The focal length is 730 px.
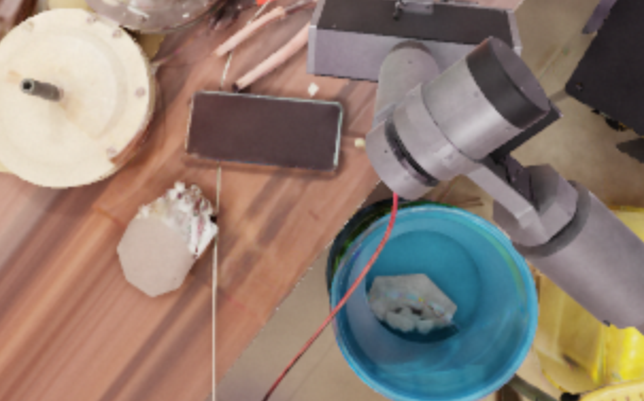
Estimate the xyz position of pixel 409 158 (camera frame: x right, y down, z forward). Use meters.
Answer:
(0.050, -0.026, 0.430)

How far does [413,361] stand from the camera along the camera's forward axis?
44.43 inches

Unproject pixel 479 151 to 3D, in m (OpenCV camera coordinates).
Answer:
(0.088, -0.028, 0.418)

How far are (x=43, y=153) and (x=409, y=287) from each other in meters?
0.654

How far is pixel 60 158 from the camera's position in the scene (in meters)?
0.745

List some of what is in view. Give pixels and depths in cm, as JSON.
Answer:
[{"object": "blue bucket", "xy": [438, 251], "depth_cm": 121.3}, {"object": "cream fan motor", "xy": [69, 68], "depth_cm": 73.9}]

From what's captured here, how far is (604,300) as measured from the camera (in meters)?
0.484

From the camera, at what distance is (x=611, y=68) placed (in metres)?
1.172

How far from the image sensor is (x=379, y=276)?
1217mm

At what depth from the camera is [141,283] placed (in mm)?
786

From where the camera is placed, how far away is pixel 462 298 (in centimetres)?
121.3

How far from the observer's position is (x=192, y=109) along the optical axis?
2.559 ft
